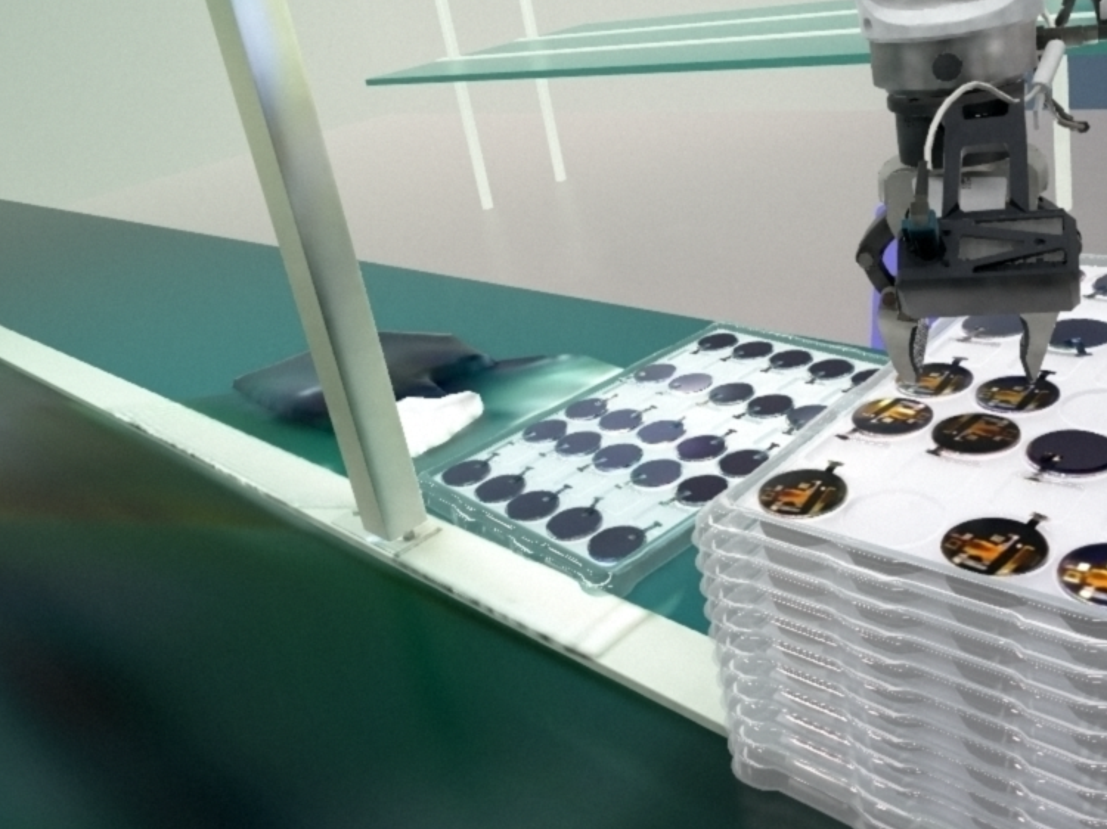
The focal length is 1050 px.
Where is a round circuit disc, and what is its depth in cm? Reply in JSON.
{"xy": [980, 546], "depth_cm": 46.4}
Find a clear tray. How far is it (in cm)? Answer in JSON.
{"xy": [617, 580], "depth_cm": 74.2}
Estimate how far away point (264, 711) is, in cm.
69.6
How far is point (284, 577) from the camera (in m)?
0.85
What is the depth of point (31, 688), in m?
0.77
